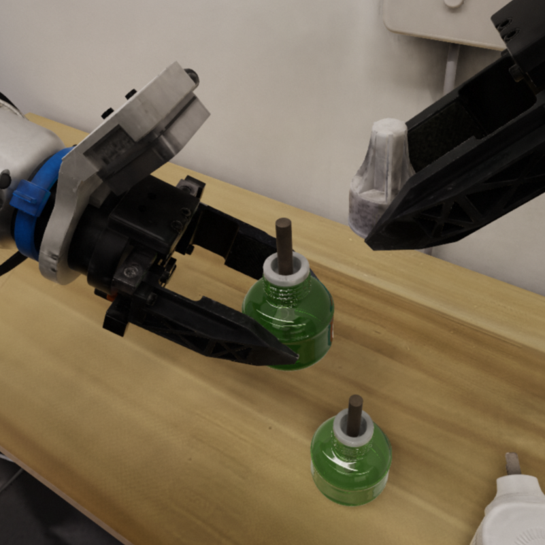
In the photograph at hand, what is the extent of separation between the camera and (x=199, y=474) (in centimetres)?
33.8

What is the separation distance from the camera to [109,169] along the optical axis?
228 mm

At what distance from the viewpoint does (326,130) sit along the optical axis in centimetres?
45.8

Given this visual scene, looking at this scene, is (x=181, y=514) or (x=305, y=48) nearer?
(x=181, y=514)

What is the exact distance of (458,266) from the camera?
0.448m

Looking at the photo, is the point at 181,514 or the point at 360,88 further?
the point at 360,88

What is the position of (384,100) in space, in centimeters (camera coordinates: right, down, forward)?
(8.3, -12.6, 41.1)

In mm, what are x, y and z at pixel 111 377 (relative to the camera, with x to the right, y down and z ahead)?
(-109, 71, 390)

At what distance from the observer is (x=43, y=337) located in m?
0.418

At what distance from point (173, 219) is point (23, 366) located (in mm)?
212

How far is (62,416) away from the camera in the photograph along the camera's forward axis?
37.1 cm

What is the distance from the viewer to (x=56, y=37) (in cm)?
57.8

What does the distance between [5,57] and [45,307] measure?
0.370 meters

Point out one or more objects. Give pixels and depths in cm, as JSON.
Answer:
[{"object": "power strip cord", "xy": [452, 69], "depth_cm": 34.9}, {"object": "green liquid bottle", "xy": [292, 290], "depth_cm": 25.5}]

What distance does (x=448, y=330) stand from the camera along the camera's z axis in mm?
404

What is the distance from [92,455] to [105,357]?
74 mm

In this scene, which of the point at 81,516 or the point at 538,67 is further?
the point at 81,516

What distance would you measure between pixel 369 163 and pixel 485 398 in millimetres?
229
